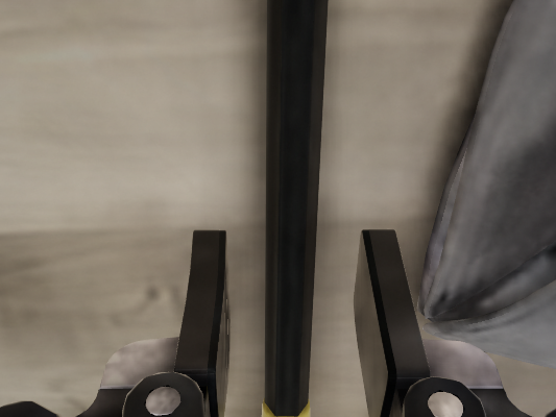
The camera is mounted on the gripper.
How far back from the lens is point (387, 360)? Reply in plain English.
Close to 105mm.
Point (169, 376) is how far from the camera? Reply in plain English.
Somewhere near 99mm.
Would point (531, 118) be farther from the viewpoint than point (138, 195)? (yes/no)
no
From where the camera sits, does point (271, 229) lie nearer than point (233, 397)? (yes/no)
yes
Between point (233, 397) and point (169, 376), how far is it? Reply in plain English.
Estimated: 93mm.
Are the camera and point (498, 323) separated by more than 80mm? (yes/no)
yes
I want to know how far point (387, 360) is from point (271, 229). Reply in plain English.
The distance is about 49mm.
